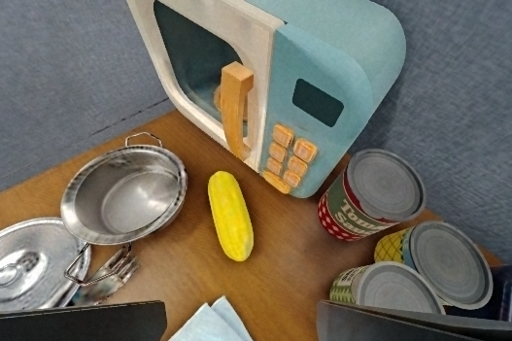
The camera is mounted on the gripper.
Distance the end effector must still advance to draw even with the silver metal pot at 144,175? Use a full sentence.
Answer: In the gripper's forward direction, the gap from the tips to the silver metal pot at 144,175 measures 143 millimetres.
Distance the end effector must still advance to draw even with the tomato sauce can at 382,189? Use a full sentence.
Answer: In the gripper's forward direction, the gap from the tips to the tomato sauce can at 382,189 measures 83 millimetres.
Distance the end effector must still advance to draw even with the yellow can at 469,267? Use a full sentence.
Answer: In the gripper's forward direction, the gap from the tips to the yellow can at 469,267 measures 75 millimetres.
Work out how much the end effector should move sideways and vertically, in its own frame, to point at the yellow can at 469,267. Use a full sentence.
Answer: To center the yellow can at 469,267 on the tool axis, the gripper moves 167 millimetres to the right and 38 millimetres down.
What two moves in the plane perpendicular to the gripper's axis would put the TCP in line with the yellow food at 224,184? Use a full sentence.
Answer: The in-plane displacement from the gripper axis to the yellow food at 224,184 amounts to 37 millimetres to the left and 20 millimetres up.
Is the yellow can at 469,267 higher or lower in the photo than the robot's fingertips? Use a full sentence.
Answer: In the photo, the yellow can at 469,267 appears higher than the robot's fingertips.
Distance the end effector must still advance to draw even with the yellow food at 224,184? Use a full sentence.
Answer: In the gripper's forward direction, the gap from the tips to the yellow food at 224,184 measures 121 millimetres.
